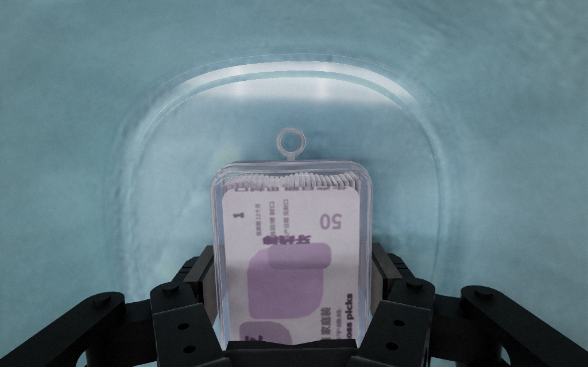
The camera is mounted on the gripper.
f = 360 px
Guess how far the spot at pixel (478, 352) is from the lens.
100 millimeters

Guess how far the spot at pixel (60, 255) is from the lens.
151 millimeters

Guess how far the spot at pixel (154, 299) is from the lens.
104 millimeters

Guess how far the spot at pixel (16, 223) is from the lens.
133 millimeters

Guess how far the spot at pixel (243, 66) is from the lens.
158 millimeters

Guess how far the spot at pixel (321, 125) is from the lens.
162 millimeters

